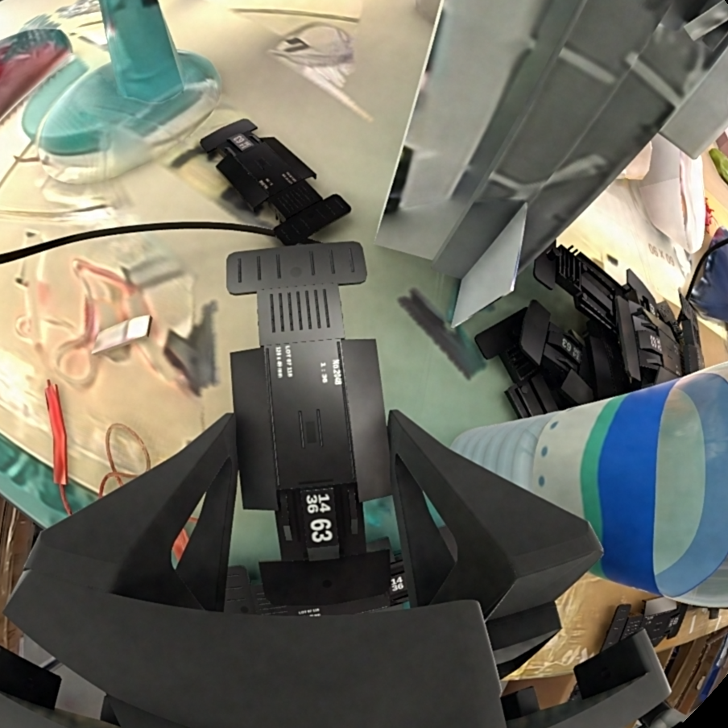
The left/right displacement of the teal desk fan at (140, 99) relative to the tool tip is 13.4 cm left.
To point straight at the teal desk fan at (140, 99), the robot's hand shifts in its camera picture up.
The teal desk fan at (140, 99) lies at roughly 22.4 cm from the camera.
